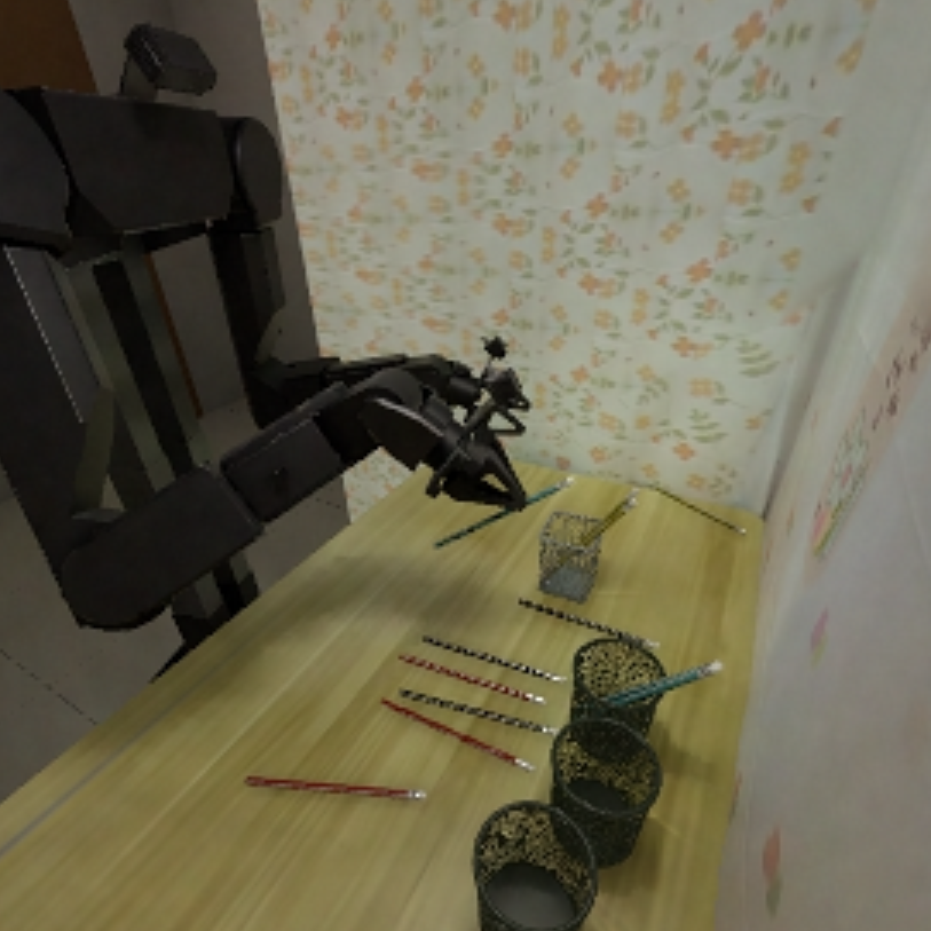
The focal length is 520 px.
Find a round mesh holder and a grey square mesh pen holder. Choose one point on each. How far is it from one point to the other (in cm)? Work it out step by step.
Round mesh holder: at (520, 918), depth ≈ 41.9 cm
Grey square mesh pen holder: at (578, 596), depth ≈ 71.1 cm
Offset across the image ≈ 25.0 cm
Depth offset = 71.1 − 41.9 = 29.2 cm
Total distance = √(offset across the image² + depth offset²) = √(25.0² + 29.2²) = 38.4 cm
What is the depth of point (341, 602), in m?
0.742
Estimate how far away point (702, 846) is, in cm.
45.8
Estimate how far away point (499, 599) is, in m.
0.732
